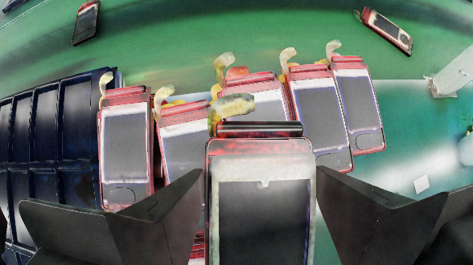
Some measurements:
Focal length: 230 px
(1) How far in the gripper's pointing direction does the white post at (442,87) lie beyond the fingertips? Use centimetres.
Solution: 18.0 cm
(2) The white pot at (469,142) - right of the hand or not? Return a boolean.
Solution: true
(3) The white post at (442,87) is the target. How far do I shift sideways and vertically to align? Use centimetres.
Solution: 35.3 cm right; 5.4 cm up
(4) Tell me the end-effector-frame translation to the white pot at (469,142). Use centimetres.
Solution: 37.7 cm right; 2.1 cm down; 10.9 cm forward
